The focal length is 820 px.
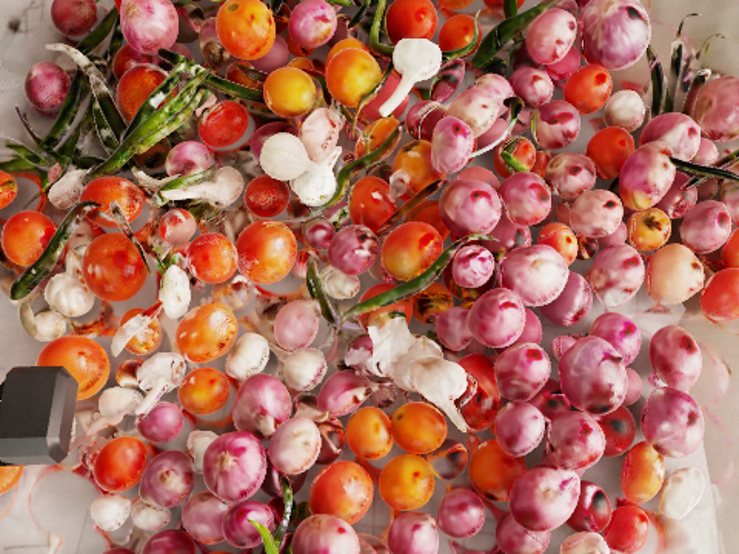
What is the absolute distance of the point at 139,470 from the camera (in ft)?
2.059

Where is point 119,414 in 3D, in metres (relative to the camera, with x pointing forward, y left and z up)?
(0.622, 0.192, -0.106)

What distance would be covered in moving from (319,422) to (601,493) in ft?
0.720

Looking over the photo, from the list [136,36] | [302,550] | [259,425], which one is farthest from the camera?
[136,36]

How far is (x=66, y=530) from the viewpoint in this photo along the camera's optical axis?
2.106 feet

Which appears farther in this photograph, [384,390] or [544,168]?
[544,168]

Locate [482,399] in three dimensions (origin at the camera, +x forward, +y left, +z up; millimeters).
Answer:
(611, -84, -91)

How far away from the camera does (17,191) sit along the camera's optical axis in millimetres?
705

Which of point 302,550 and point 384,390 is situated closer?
point 302,550

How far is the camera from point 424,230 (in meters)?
0.623

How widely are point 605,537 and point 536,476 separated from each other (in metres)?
0.082

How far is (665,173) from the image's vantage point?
0.640 meters

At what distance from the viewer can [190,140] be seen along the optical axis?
698mm

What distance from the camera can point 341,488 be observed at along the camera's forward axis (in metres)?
0.601

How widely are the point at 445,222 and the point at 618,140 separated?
16.5cm

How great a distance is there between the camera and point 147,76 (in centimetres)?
67.5

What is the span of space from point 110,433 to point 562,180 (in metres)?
0.418
